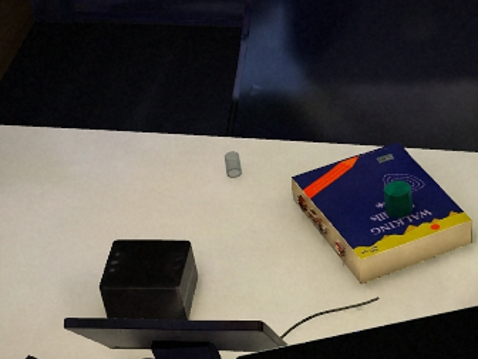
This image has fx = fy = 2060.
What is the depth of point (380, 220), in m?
3.043
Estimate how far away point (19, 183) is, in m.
3.275
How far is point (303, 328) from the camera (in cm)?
293.4
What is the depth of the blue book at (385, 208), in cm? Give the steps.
Real size ≈ 19.5 cm
Endpoints: (320, 233), (440, 188)
Apparent size = √((440 − 320)² + (233 − 188)²) = 128 px
Distance = focal length × real size ÷ apparent size = 2060 × 19.5 ÷ 128 = 313.8 cm
